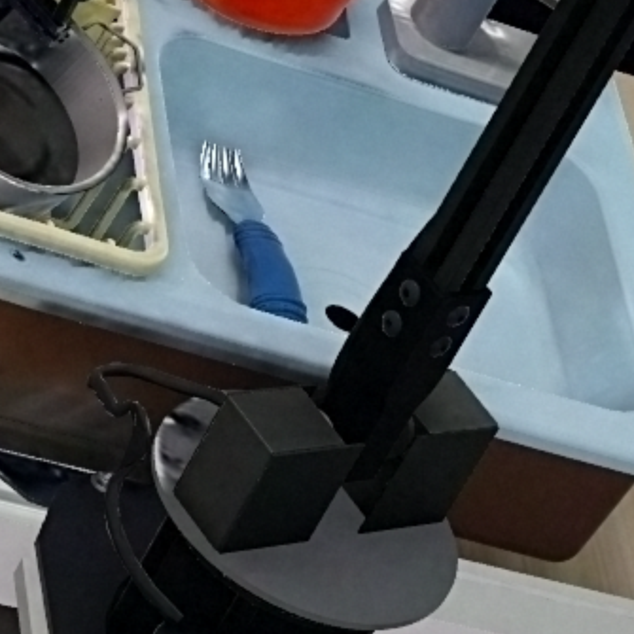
### What is the distance between the camera and the blue handled fork near (286, 298)?
1.62 m.

### depth from camera for point (318, 57)
1.69 m.

### Farther one, point (237, 545) or point (576, 375)?
Point (576, 375).

### What depth would a depth sensor at the camera report for point (59, 307)?
1.49 m.

### From this vantage point, how far off is point (574, 485)?
1.61 m.

### the camera and point (152, 19) more than 3.7 m apart?
No.

### how far away is point (108, 309) from the camera in this shot
1.50 m.

